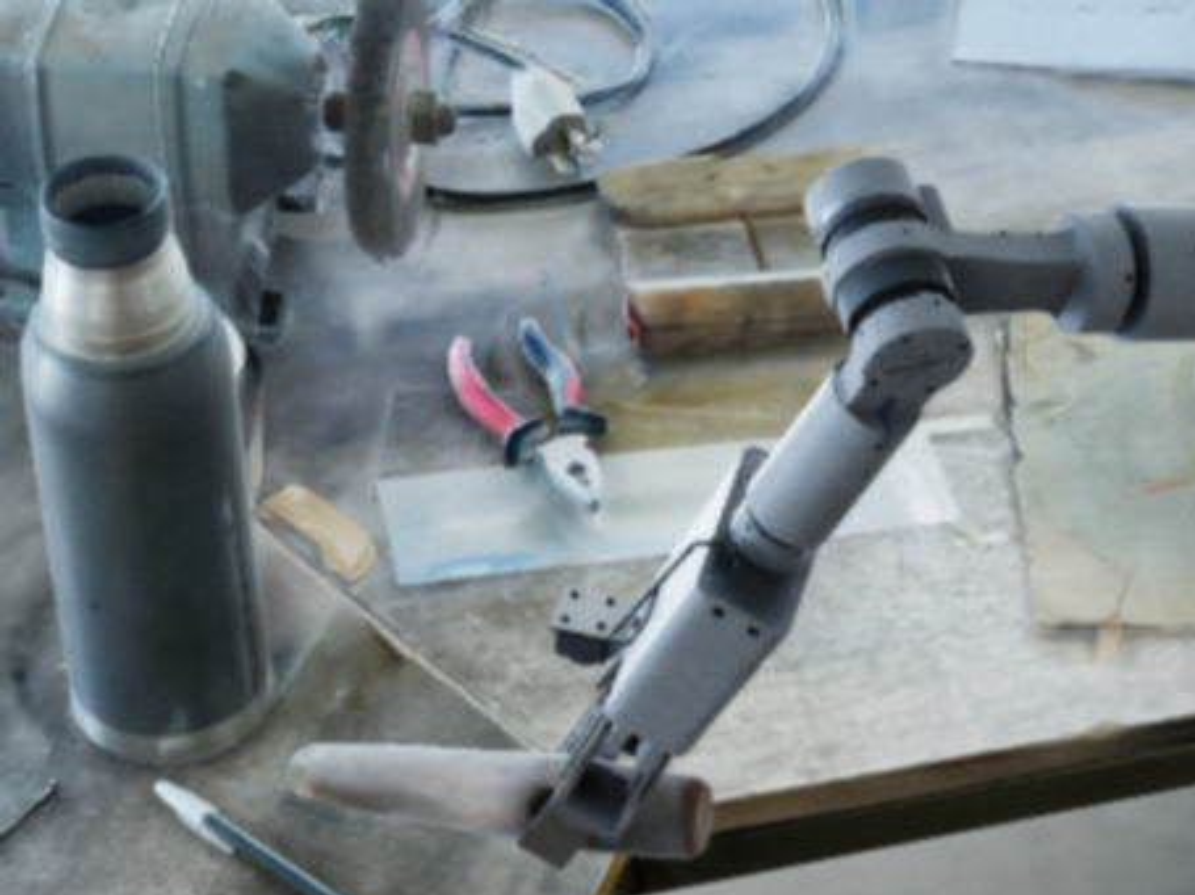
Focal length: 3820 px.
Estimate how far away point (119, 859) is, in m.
1.793
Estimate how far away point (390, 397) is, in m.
2.059
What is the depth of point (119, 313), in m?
1.680
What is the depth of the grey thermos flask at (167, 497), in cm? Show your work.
Actual span ≈ 9.5 cm
Edge pixels: (42, 513), (249, 487)
Span in pixels = sqrt((249 - 42)^2 + (513 - 487)^2) = 209 px
Depth = focal length * actual span / span in pixels = 3820 * 9.5 / 209 = 173.6 cm
